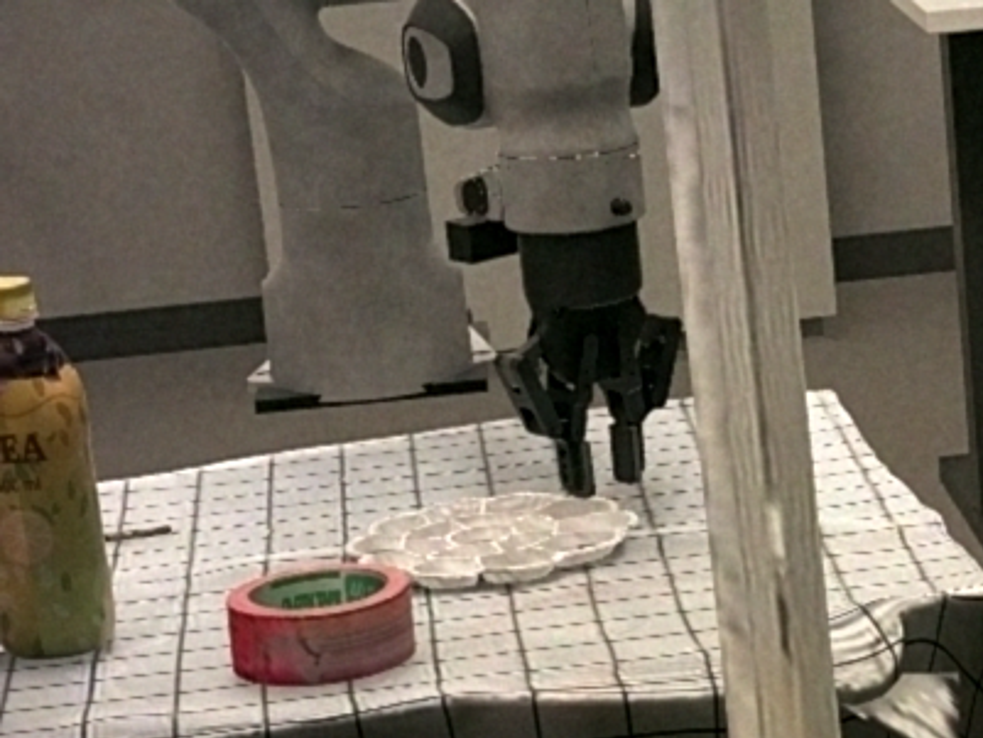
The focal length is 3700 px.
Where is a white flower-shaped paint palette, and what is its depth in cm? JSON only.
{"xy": [511, 518], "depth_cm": 234.4}
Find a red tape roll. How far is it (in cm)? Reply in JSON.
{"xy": [297, 621], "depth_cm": 205.5}
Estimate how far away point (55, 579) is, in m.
2.130
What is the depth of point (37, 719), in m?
2.046
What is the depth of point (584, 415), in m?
2.323
